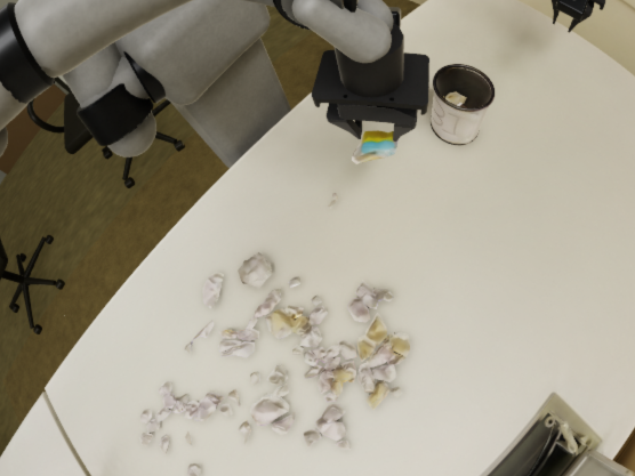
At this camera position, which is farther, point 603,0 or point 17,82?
point 603,0

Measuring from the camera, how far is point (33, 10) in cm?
10.0

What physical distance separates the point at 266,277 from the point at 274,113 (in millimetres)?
318

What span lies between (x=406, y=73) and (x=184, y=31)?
259 millimetres

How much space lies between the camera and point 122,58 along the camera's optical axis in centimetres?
33.6

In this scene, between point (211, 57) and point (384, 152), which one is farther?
point (211, 57)

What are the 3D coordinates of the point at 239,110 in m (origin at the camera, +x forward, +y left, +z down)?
(0.522, 0.129, -0.212)

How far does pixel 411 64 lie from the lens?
270mm

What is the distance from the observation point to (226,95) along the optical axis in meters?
0.479

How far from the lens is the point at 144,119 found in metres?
0.380

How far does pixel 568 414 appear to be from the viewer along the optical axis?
1.118ft

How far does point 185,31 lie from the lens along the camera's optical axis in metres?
0.323

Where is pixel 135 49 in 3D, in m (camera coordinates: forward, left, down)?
(0.309, 0.211, -0.218)

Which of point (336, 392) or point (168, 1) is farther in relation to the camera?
point (336, 392)

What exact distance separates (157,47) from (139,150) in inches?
5.85

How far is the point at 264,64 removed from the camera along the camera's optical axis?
1.646ft

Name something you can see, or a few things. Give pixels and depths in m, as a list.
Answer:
- white paper scrap (254, 273): 0.481 m
- tan paper scrap (372, 332): 0.433 m

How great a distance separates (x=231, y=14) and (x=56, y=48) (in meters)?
0.301
